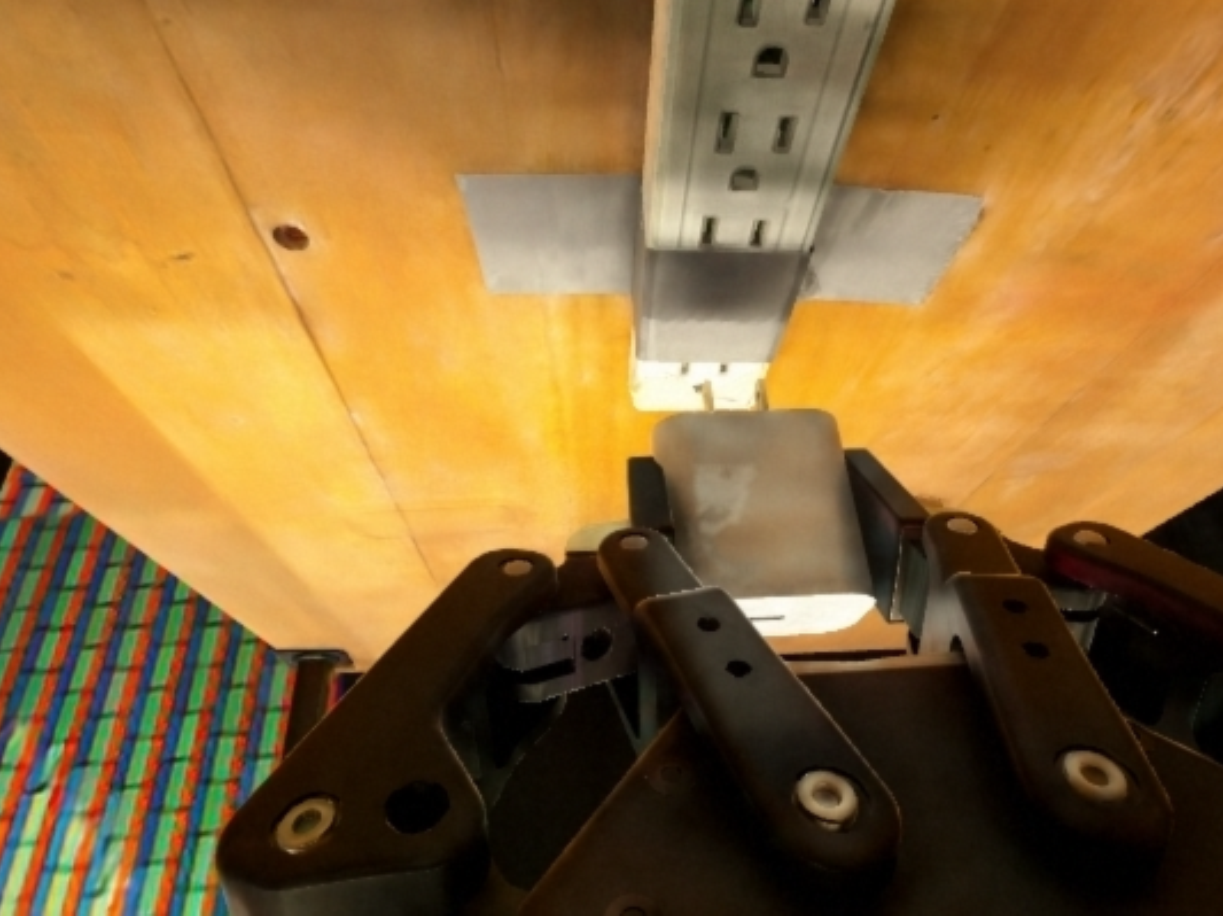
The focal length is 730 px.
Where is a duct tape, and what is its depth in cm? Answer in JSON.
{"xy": [909, 244], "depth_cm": 22.8}
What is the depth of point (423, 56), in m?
0.166
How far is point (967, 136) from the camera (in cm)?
19.5
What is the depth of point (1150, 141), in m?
0.200
